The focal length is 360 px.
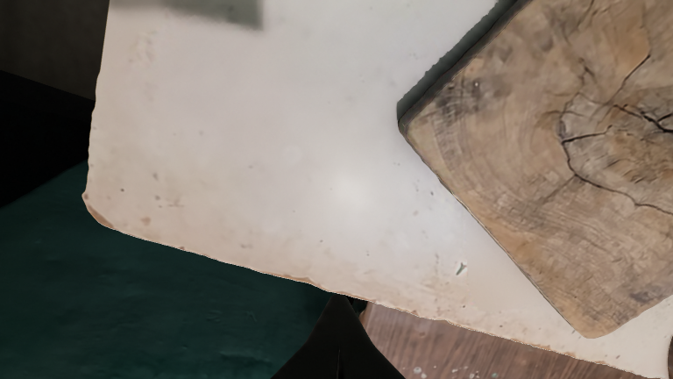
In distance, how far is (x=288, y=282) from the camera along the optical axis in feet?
2.05

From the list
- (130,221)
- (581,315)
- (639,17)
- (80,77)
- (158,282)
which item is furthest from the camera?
(80,77)

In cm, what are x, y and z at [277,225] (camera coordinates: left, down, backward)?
(4.9, 3.0, -29.4)

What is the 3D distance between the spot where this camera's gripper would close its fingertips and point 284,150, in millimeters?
176

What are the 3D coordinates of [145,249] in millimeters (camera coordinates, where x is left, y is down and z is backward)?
(304, 96, -566)

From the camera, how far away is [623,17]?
0.755 feet

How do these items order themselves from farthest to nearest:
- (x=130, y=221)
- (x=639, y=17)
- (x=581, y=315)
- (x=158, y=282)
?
(x=158, y=282) > (x=581, y=315) > (x=130, y=221) > (x=639, y=17)

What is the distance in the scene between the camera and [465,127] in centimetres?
24.7

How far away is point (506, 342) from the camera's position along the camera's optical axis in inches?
14.81

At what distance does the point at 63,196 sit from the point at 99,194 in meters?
0.44

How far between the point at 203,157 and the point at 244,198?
4.4cm

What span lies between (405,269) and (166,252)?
426 millimetres

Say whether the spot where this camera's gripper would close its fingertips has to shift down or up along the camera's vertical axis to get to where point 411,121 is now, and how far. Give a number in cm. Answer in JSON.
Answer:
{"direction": "up", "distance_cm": 8.6}

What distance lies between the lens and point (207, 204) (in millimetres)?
282

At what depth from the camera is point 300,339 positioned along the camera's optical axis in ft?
1.70

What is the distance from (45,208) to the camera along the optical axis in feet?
1.86

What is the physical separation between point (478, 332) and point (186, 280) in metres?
0.41

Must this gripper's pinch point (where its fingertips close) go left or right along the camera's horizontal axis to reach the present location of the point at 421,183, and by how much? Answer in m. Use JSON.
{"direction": "right", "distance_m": 0.070}

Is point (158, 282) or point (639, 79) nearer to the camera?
point (639, 79)

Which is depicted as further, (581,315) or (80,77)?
(80,77)

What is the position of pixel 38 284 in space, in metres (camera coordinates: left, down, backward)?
(0.370, 0.118, -0.441)

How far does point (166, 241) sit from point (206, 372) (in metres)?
0.22

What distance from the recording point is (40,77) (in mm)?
863

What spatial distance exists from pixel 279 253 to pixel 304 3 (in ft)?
0.63

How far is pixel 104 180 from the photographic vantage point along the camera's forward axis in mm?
268

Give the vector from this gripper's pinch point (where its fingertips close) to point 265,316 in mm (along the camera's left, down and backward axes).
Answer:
(108, 151, -419)

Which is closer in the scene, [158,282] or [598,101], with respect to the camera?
[598,101]
